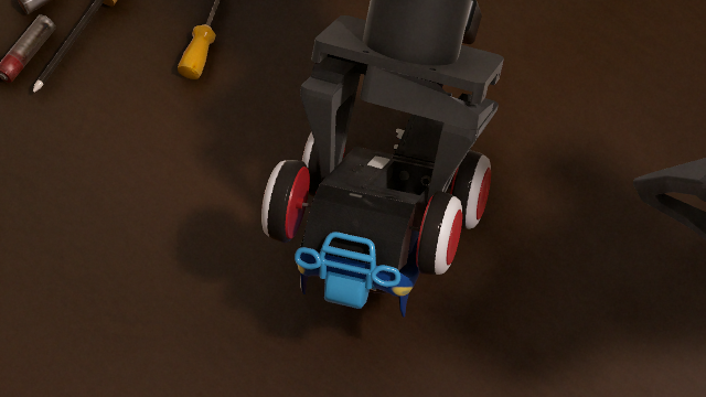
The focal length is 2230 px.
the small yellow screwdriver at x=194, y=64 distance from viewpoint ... 1.45 m
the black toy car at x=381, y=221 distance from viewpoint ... 1.28 m
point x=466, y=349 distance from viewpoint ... 1.37 m
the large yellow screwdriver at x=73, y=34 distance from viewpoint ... 1.46 m
